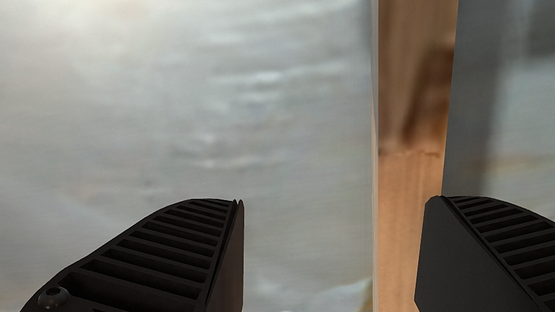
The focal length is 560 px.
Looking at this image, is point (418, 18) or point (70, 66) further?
point (70, 66)

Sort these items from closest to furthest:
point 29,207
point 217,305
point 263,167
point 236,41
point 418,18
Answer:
point 217,305
point 418,18
point 236,41
point 263,167
point 29,207

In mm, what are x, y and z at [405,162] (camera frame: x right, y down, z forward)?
(28, 1, 124)

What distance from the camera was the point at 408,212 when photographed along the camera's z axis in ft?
0.438

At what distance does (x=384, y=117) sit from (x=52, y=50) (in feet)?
0.411

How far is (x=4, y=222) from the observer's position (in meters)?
0.246

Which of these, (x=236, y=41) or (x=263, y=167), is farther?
(x=263, y=167)

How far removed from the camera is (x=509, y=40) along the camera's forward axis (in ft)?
0.557

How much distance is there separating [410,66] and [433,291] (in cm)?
4.4

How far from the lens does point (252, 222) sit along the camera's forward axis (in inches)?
9.05

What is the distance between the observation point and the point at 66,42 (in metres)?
0.186

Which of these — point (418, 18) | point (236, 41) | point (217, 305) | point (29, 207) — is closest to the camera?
point (217, 305)

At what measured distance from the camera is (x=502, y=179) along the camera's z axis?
0.203 metres

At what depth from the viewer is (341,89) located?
0.612 ft

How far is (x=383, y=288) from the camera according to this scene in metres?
0.151

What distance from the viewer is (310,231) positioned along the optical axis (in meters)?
0.230

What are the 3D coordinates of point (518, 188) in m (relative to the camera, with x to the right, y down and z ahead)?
(0.088, 0.012, 0.205)

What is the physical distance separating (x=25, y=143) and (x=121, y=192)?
0.041m

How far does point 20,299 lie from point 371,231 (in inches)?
7.15

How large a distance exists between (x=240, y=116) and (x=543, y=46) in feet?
0.329

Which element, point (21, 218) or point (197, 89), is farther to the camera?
point (21, 218)

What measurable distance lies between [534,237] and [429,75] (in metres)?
0.038

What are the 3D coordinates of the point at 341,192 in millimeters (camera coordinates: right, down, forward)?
(25, 14, 215)
